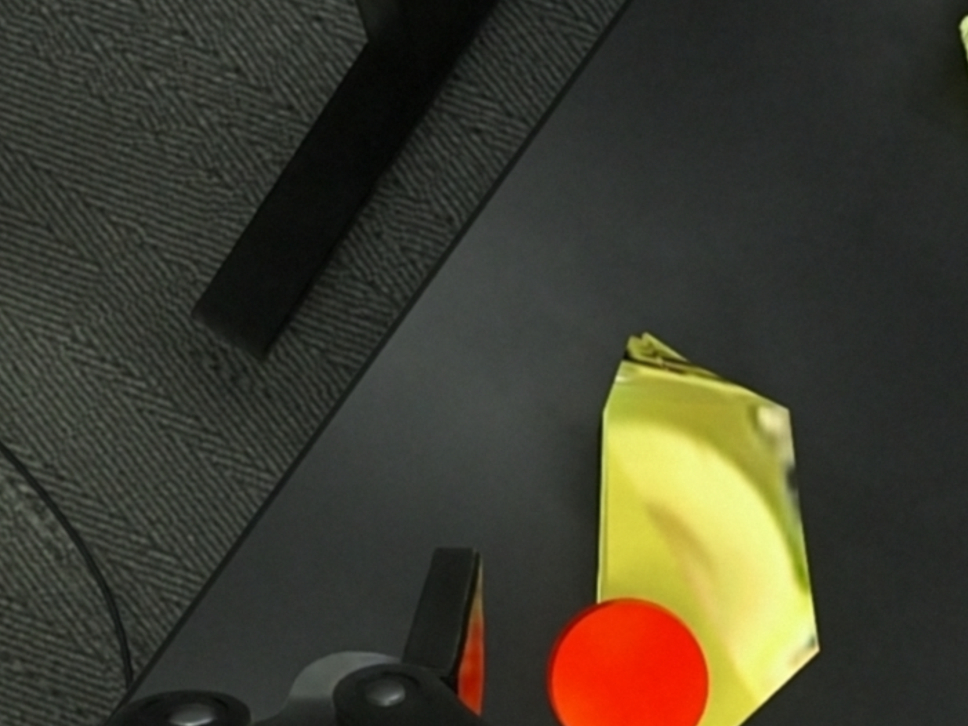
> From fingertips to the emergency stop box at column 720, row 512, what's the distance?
7.1 cm
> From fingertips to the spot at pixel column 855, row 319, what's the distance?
15.5 cm
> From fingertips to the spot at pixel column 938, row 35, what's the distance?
20.8 cm
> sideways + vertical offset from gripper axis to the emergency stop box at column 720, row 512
0.3 cm to the right, 1.9 cm down
